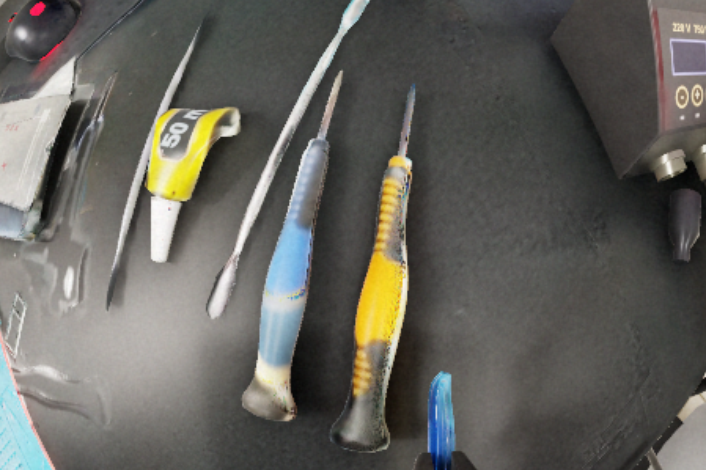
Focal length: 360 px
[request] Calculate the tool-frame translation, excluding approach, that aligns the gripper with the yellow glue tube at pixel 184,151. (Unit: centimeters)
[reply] 9.5 left; 8.6 up
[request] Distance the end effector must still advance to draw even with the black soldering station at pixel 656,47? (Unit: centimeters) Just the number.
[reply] 3.5
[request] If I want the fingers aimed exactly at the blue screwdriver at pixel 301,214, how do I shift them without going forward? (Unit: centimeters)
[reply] 4.6 left; 6.2 up
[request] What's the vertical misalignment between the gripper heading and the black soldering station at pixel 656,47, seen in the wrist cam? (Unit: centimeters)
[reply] 12.5 up
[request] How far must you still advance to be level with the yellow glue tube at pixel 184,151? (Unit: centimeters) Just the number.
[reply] 5.4
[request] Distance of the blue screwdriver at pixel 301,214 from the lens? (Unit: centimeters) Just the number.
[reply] 12.4
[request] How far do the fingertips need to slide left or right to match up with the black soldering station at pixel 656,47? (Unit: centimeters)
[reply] 7.9 right
